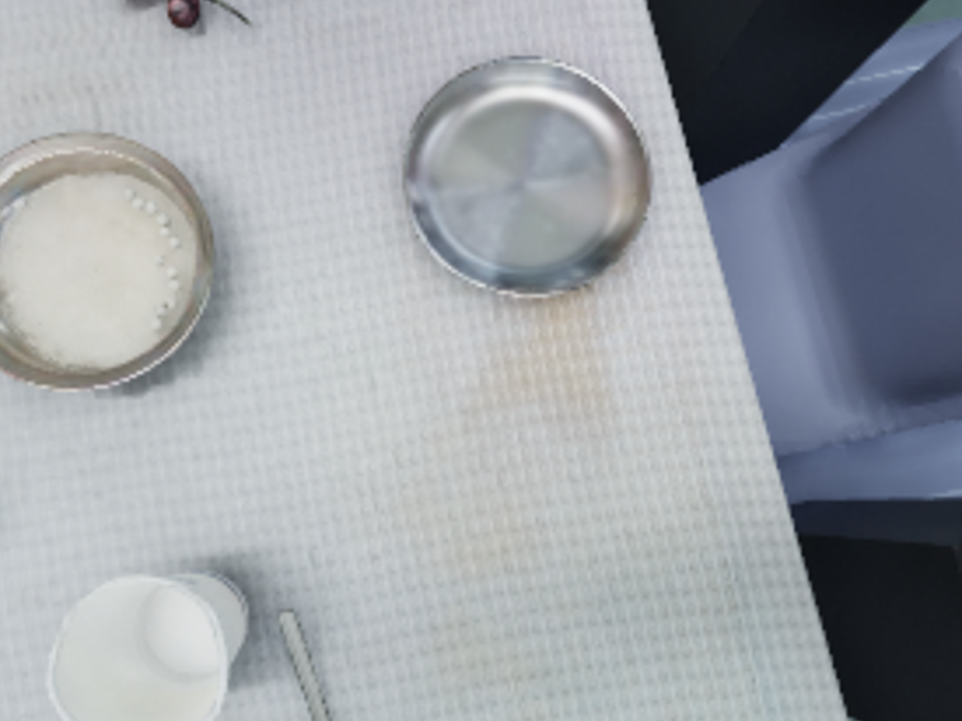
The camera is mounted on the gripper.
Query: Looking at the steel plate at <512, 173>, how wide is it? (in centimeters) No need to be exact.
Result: 14 cm
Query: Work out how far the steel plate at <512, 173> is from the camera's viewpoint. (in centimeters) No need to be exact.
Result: 38 cm
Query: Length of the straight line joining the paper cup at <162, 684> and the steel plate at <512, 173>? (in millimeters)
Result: 335 mm
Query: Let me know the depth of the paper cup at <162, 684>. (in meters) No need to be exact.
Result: 0.33 m
